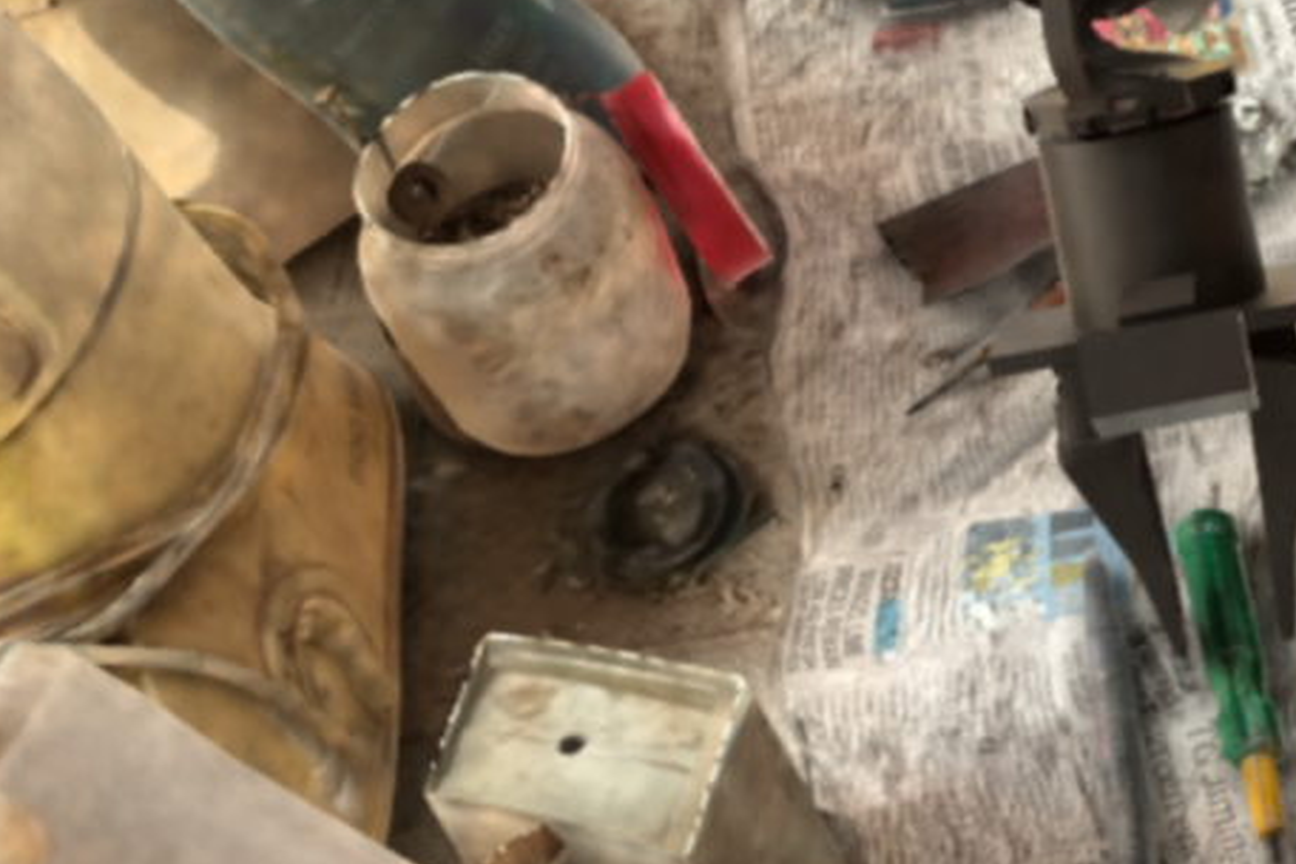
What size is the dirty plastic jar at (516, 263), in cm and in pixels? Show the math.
Actual size ≈ 12.7 cm
Edge pixels: (443, 79), (588, 443)
Apparent size = sqrt((588 - 443)^2 + (443 - 79)^2) = 392 px
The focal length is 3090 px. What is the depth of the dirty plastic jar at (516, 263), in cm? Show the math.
Distance from the camera = focal length * actual size / apparent size = 3090 * 12.7 / 392 = 100.1 cm
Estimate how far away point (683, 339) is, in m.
1.022
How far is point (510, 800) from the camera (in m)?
0.806
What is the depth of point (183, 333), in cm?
90.1
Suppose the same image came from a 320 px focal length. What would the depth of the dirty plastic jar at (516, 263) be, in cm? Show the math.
Distance from the camera = focal length * actual size / apparent size = 320 * 12.7 / 392 = 10.4 cm
